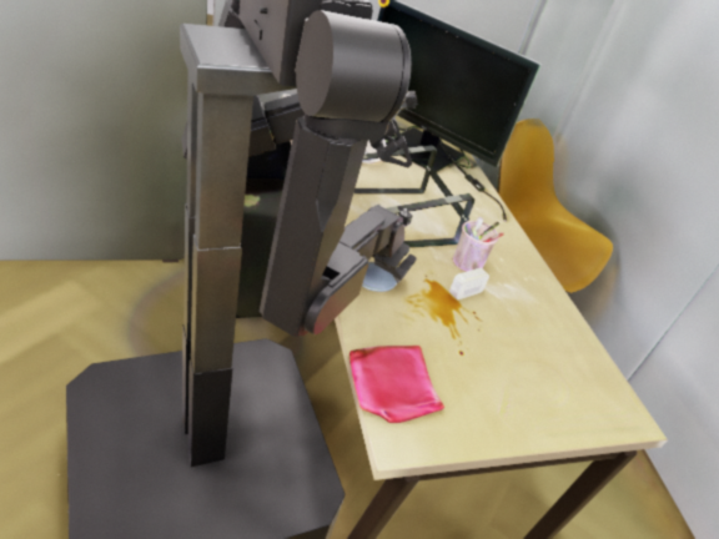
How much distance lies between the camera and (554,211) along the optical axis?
2258mm

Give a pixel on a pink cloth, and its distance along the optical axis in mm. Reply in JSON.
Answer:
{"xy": [401, 379], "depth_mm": 1057}

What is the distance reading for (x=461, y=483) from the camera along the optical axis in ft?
5.84

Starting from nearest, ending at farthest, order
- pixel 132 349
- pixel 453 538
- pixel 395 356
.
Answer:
pixel 395 356 < pixel 453 538 < pixel 132 349

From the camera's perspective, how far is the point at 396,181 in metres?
1.64

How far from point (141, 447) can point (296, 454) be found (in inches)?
14.85

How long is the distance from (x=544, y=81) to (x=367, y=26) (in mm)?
1785

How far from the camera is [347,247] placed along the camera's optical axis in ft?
3.18

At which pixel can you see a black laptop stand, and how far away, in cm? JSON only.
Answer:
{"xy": [457, 200], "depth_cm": 135.0}

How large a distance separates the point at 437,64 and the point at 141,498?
1.36 m

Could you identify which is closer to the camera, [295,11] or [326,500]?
[295,11]

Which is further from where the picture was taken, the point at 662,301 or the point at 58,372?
the point at 662,301

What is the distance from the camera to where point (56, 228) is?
2073 mm

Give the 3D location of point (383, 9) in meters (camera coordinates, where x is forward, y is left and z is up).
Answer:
(1.653, -0.072, 0.760)

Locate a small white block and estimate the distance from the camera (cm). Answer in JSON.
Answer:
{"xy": [478, 277], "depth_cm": 126.6}

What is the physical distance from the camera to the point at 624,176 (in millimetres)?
2211

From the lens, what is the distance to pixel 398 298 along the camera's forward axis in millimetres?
1244

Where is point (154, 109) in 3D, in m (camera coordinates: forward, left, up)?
(1.866, 0.665, 0.521)

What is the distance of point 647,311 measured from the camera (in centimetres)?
205.5

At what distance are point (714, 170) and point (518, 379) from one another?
1.20 meters
